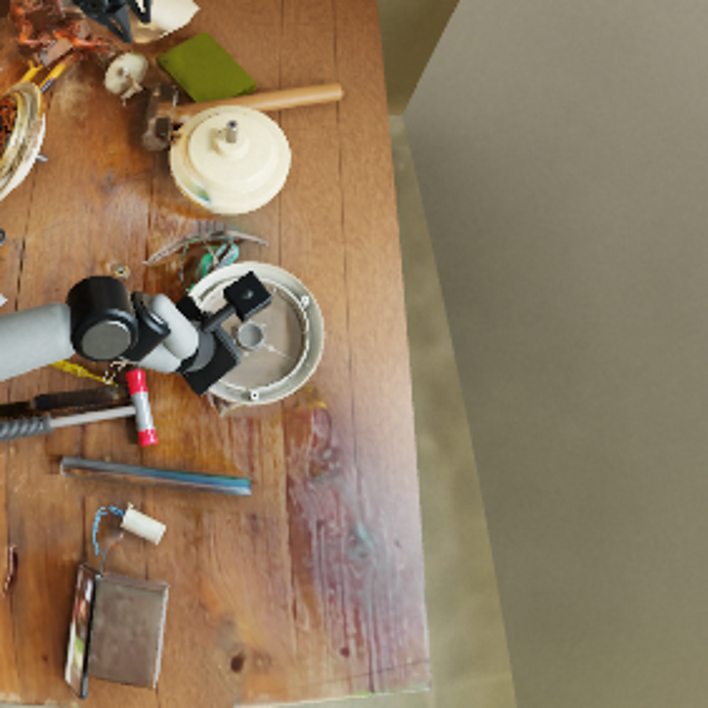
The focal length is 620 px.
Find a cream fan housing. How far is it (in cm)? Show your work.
Position in the image: (214, 159)
Edge pixels: (170, 159), (288, 159)
Span in the image = 288 - 170 = 118 px
Physical span ~ 17.5 cm
Depth = focal length * physical span / span in the image = 620 * 17.5 / 118 = 91.9 cm
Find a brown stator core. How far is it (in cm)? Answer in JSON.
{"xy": [38, 46], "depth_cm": 85.5}
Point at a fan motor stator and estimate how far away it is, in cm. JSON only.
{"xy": [18, 131], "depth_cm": 73.7}
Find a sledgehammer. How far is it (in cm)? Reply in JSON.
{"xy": [164, 99], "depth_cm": 88.9}
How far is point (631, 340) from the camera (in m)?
2.004
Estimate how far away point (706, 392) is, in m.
2.029
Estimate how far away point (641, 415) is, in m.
1.932
